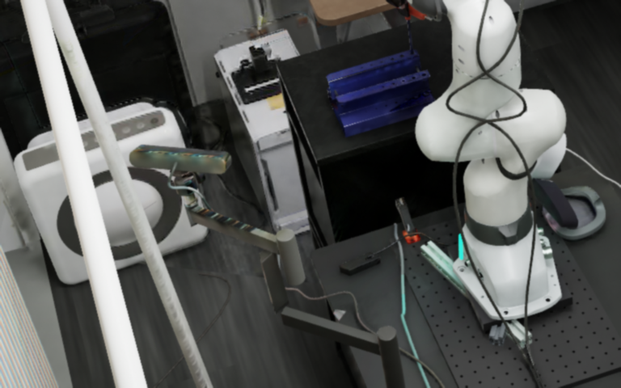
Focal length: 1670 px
Weighing the blue tool holder located at (x=376, y=94) against pixel (x=445, y=127) for camera distance, the nearer is pixel (x=445, y=127).
Judging by eye, the black hub located at (x=358, y=267) is 10.4 feet from the camera.
Between pixel (x=5, y=174) and pixel (x=379, y=73), the lens is nearest to pixel (x=379, y=73).
The real-world distance between the blue tool holder located at (x=376, y=94) and the black hub located at (x=358, y=267) is approximately 1.2 feet.
The straight-line distance between pixel (x=445, y=127) and pixel (x=589, y=201) is 1.8 feet.
Pixel (x=437, y=252) appears at a camera distance of 10.3 feet.
The distance between the lens and pixel (x=172, y=316) is 11.4 feet.
